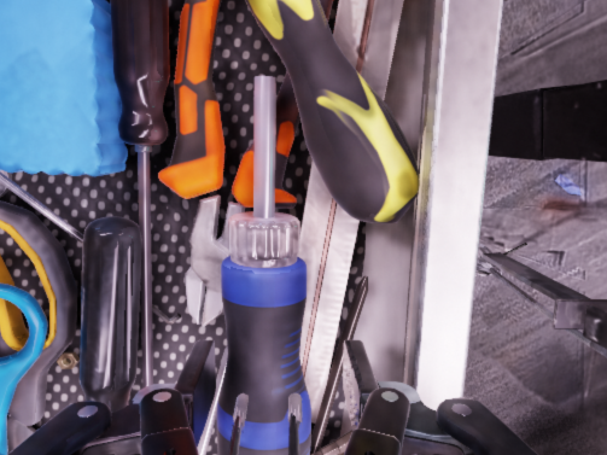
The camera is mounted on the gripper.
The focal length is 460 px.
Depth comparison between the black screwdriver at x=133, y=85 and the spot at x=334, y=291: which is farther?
The spot at x=334, y=291
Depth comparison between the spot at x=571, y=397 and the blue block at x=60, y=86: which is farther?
The spot at x=571, y=397
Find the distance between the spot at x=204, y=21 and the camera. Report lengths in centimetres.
Roughly 16.8 cm
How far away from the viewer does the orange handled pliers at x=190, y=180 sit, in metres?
Roughly 0.174 m
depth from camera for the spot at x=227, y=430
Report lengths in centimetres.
Roughly 17.8 cm
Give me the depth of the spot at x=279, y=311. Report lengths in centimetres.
Roughly 16.8 cm
